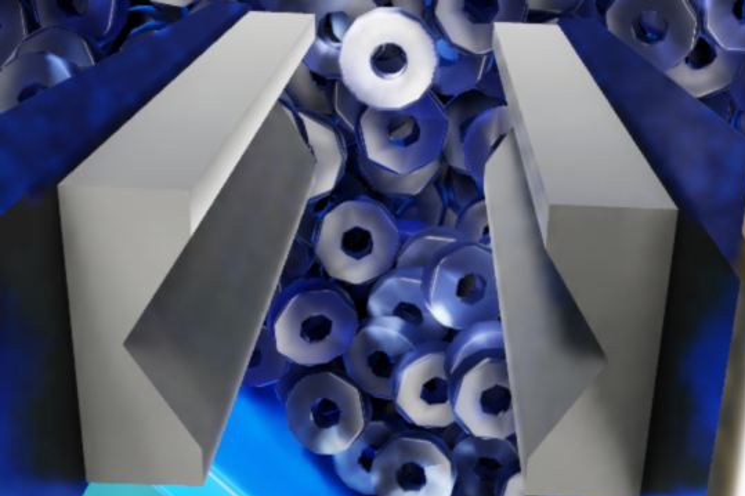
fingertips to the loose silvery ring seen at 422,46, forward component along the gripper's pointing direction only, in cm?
Still 3.0cm.
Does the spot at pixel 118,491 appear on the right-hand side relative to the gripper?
no
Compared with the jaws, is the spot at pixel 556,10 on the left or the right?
Right for the spot at pixel 556,10.
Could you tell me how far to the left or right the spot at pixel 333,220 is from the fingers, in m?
It's 0.013m to the left.
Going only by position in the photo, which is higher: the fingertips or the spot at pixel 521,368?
The fingertips are higher in the photo.
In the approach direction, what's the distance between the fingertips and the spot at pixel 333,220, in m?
Around 0.041m to go.
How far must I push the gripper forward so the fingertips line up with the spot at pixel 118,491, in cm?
Something like 6.0cm.
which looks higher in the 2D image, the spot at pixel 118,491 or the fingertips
The fingertips are higher in the 2D image.
